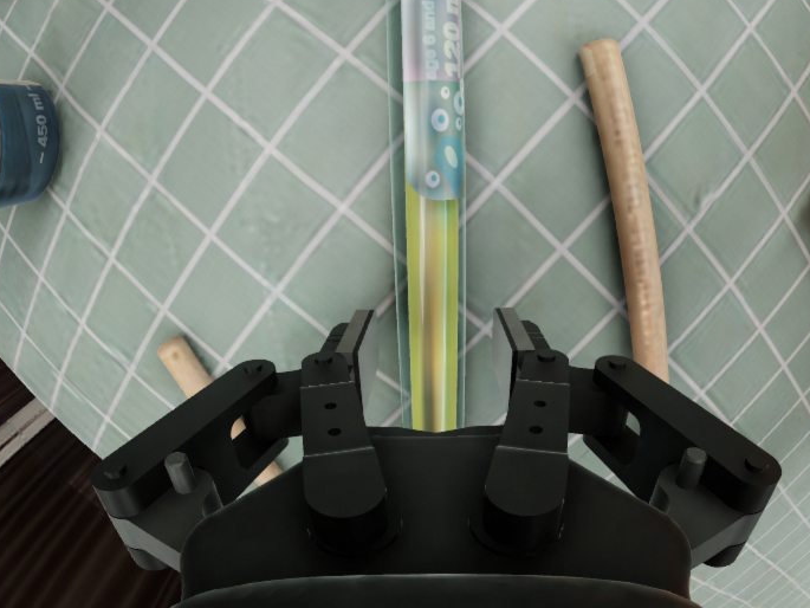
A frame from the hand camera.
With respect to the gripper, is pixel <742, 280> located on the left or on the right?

Pretty sure it's right.

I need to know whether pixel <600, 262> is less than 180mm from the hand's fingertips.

Yep.

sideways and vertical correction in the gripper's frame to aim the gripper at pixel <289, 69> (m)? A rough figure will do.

It's 0.06m left and 0.10m up.

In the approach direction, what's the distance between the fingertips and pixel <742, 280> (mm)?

About 31mm, forward only.

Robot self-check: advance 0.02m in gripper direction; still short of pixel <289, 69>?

Yep.

